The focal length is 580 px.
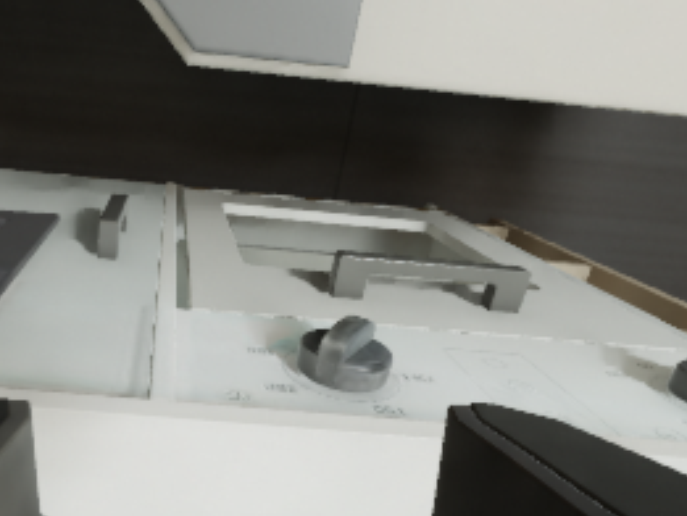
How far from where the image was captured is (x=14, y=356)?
0.689 feet

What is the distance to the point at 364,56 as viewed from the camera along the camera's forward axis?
291mm

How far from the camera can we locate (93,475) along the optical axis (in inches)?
7.04

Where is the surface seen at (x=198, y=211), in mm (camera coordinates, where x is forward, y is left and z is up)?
(542, 141, 41)

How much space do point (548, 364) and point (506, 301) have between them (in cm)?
7.8

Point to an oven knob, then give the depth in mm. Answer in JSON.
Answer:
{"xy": [346, 364], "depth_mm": 245}

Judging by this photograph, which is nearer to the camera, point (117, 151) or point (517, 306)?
point (517, 306)

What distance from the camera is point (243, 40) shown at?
26.8 cm

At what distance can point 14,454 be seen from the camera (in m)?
0.05

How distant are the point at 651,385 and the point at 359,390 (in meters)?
0.16

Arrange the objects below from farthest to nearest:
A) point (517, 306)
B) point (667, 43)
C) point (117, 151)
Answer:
1. point (117, 151)
2. point (517, 306)
3. point (667, 43)

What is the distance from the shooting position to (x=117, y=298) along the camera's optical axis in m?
0.29

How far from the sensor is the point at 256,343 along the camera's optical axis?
278 millimetres

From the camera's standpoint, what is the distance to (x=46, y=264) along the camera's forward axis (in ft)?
1.06

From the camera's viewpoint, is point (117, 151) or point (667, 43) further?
point (117, 151)

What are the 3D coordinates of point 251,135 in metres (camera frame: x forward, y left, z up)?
(0.708, 0.118, 0.138)

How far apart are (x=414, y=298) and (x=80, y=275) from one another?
21.0cm

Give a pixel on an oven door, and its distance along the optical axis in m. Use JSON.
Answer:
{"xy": [496, 290], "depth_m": 0.397}

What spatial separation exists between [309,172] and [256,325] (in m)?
0.46
